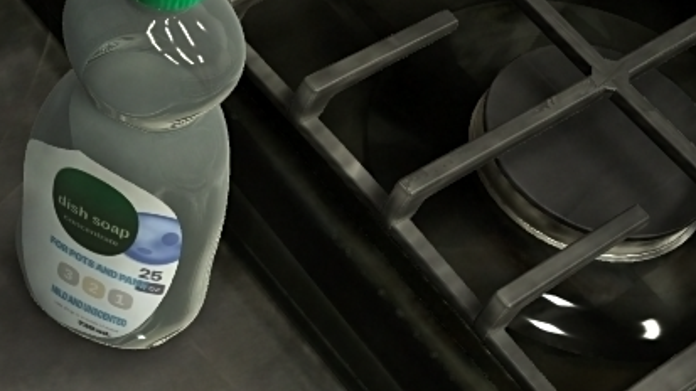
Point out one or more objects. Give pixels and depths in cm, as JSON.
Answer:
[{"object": "soap bottle", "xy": [137, 182], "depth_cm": 54.6}]

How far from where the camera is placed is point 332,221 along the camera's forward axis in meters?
0.619

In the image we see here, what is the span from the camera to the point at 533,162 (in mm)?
668

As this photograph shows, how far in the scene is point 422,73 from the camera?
0.709 metres

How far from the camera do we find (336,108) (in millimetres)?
693

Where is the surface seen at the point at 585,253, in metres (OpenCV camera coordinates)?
(0.092, 0.023, 0.607)

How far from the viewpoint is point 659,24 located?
0.774m

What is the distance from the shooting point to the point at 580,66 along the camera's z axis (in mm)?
673

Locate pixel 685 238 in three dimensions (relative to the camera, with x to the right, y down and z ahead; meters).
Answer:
(0.147, 0.019, 0.686)

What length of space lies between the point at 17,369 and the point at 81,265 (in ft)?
0.210

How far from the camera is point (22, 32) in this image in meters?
0.740

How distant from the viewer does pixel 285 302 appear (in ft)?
2.224
